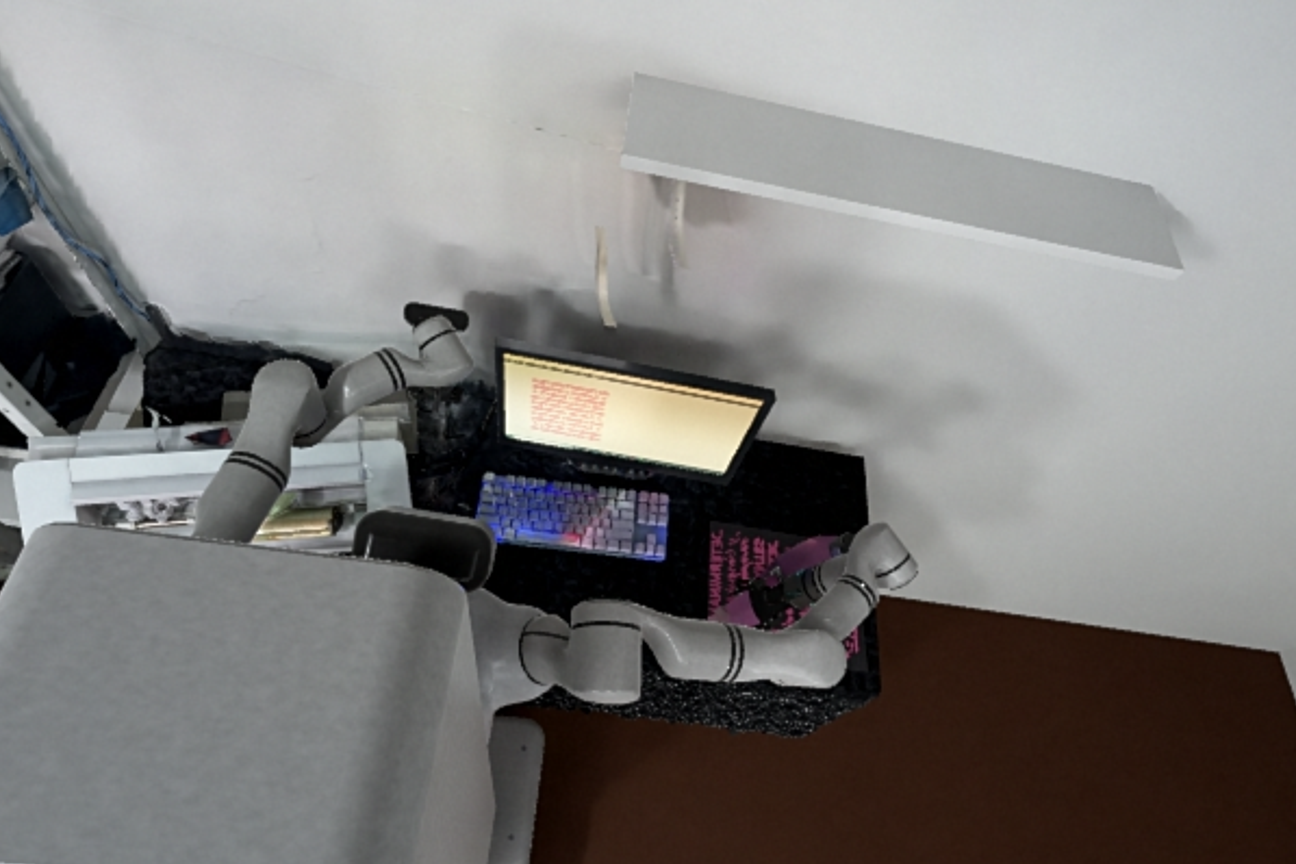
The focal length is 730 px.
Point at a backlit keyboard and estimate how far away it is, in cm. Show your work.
Position in the image: (621, 517)
Edge pixels: (477, 505), (666, 527)
Span in pixels = sqrt((666 - 477)^2 + (527 - 505)^2) = 190 px
Actual span: about 35.5 cm
Distance = focal length * actual span / span in pixels = 730 * 35.5 / 190 = 136.4 cm
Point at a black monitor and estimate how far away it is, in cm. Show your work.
Position in the image: (661, 435)
Edge pixels: (497, 395), (750, 443)
Span in pixels = sqrt((750 - 497)^2 + (443 - 395)^2) = 258 px
Actual span: about 43.8 cm
Distance = focal length * actual span / span in pixels = 730 * 43.8 / 258 = 123.9 cm
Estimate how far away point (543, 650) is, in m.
0.84
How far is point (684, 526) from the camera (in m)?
1.43
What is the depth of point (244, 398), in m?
1.39
